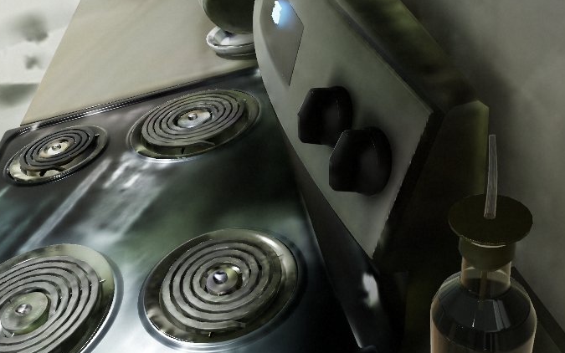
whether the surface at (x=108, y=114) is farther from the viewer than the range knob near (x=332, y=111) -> yes
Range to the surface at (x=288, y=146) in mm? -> 837
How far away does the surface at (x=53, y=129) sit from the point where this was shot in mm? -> 1059
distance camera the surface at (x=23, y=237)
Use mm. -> 768
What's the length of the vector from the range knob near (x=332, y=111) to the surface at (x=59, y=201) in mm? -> 553
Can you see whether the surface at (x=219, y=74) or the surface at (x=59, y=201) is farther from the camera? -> surface at (x=219, y=74)
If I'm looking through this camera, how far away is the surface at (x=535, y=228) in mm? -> 387
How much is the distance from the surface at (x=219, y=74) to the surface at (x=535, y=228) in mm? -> 831
